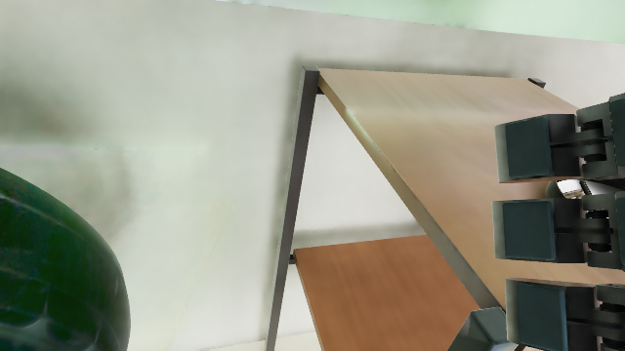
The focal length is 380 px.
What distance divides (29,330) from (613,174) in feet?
1.044

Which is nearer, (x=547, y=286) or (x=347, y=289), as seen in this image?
(x=547, y=286)

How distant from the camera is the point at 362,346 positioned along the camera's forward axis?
530 mm

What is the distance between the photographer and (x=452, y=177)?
311 mm

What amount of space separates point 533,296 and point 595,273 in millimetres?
138

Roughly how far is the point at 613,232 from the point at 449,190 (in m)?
0.161

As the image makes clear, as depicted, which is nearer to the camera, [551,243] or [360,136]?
[551,243]

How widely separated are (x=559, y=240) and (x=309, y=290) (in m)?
0.490

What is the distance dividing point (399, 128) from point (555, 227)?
0.773ft

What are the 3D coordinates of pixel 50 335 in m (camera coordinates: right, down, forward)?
(-0.174, 0.107, 0.252)

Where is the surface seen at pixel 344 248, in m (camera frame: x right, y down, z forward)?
(0.057, 0.131, 0.684)

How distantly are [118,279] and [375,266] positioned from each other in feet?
1.417

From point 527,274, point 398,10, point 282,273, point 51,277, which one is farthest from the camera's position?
point 282,273

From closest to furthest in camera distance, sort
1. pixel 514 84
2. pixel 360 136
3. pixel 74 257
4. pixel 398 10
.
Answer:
pixel 398 10
pixel 74 257
pixel 360 136
pixel 514 84

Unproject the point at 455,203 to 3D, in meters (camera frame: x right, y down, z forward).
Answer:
(0.106, 0.021, 0.282)

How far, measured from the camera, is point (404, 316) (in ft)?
1.910

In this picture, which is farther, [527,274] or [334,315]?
[334,315]

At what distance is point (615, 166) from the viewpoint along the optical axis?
132 mm

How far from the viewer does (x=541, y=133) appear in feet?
0.474

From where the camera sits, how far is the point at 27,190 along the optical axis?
265 mm

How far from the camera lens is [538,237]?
0.145 m

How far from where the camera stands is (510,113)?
454 millimetres

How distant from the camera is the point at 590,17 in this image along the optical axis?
234 millimetres
